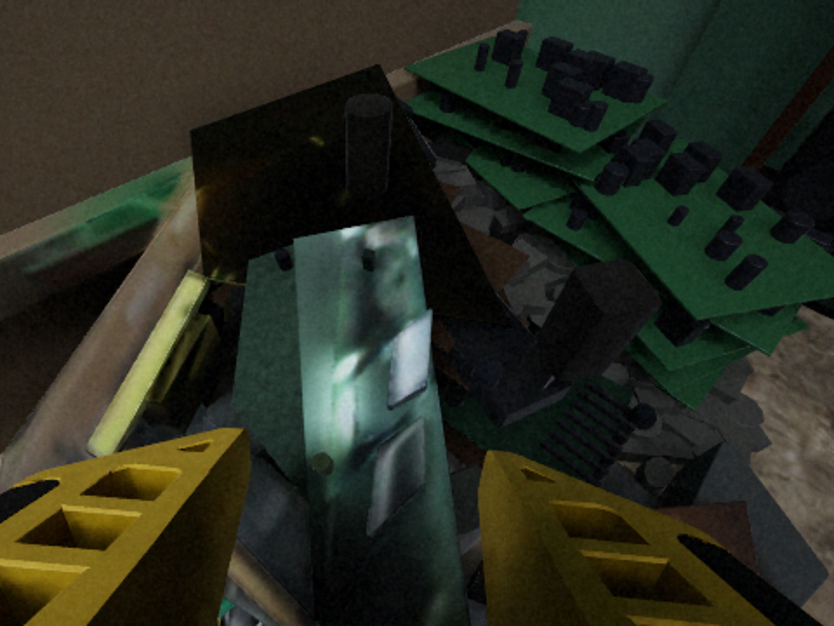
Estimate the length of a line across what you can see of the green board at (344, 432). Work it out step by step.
Actual span ~ 5.9 cm
Edges: (260, 443), (442, 420)
Span in the image = sqrt((442 - 260)**2 + (443 - 420)**2) = 183 px
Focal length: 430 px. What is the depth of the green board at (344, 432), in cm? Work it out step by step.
Distance = focal length * actual span / span in the image = 430 * 5.9 / 183 = 13.9 cm
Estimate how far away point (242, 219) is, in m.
0.199
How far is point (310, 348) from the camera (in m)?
0.156
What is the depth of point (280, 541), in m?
0.151
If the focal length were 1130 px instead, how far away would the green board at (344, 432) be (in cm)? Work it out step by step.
Distance = focal length * actual span / span in the image = 1130 * 5.9 / 183 = 36.4 cm
